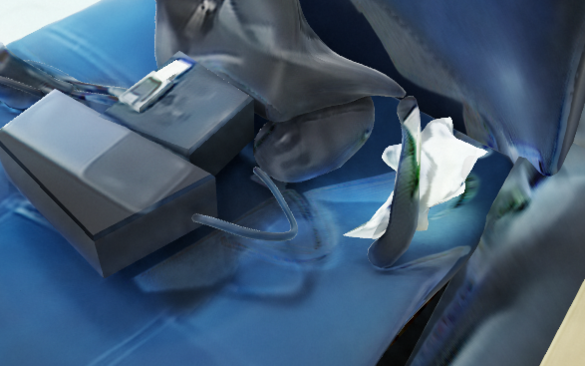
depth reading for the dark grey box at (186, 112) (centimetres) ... 59
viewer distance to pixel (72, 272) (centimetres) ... 57
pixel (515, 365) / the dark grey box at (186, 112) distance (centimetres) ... 30
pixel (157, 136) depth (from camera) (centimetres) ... 57
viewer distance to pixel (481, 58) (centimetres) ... 65
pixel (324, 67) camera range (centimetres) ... 58
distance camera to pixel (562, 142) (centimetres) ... 64
